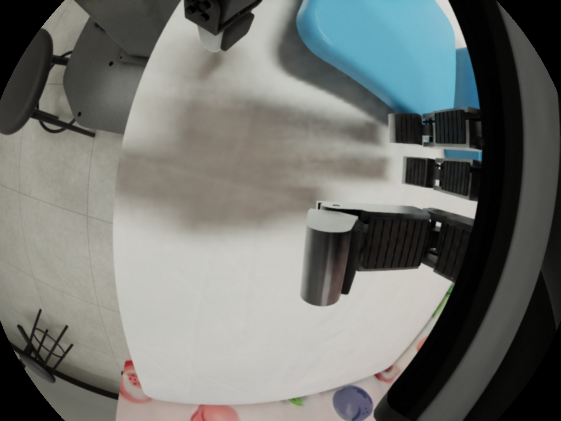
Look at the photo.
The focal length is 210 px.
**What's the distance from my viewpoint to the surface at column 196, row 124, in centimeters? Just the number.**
12.5

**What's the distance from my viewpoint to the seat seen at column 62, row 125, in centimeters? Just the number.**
38.7

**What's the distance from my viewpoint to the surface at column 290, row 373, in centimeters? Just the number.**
25.8

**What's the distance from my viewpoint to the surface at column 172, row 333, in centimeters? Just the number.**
17.2

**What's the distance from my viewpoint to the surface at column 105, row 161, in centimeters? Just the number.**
66.3

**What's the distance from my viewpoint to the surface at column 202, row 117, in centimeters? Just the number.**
12.5

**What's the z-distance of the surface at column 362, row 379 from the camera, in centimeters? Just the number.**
38.7

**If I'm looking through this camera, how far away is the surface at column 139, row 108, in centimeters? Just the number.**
10.8

